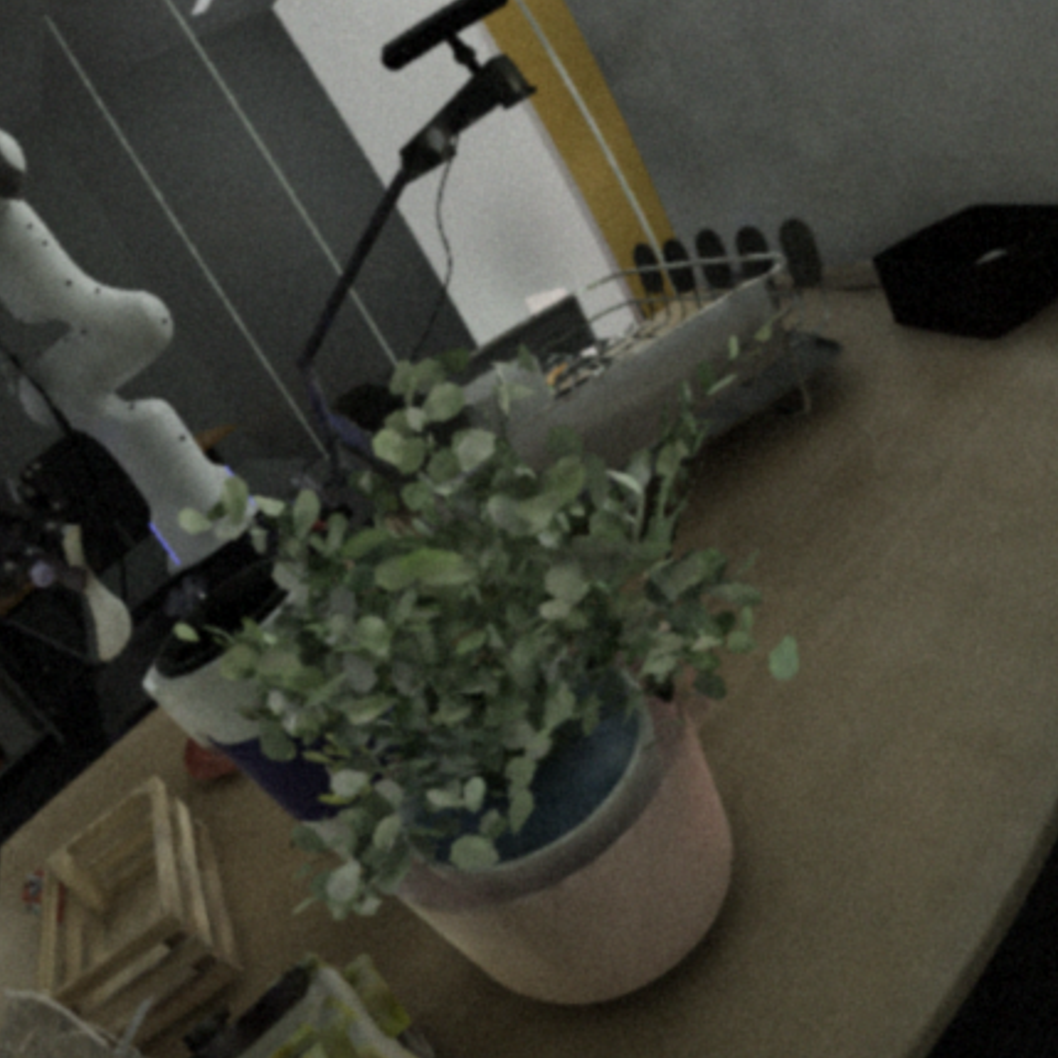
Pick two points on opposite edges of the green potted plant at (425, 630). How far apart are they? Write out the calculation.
Physical size: about 13.4 cm
Opposite edges: (224, 650), (761, 598)
Apparent size = sqrt((761 - 224)^2 + (650 - 598)^2) = 540 px
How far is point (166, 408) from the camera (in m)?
1.019
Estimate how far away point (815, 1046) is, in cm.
20.4
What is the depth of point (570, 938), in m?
0.225
